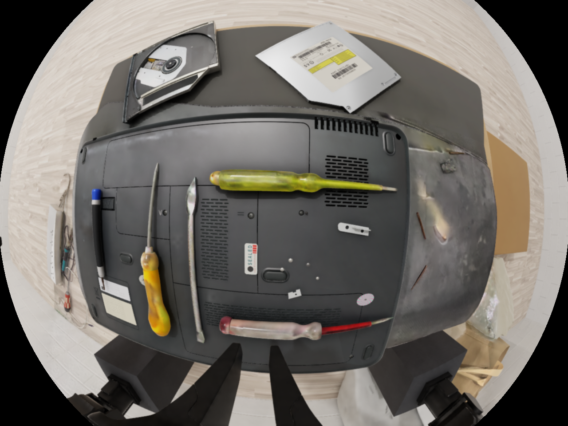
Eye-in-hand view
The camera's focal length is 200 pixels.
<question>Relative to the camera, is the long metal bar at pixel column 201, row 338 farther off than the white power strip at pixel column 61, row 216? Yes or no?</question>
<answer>no</answer>
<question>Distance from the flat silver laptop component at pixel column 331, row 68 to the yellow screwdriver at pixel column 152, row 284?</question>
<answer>Close to 11.1 inches.</answer>
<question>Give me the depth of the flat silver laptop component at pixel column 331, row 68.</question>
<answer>Its depth is about 7.0 inches.</answer>
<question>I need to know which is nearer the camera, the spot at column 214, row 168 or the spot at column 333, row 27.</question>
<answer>The spot at column 214, row 168 sits closer.</answer>
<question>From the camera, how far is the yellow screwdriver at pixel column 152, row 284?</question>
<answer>Around 5.2 inches.</answer>
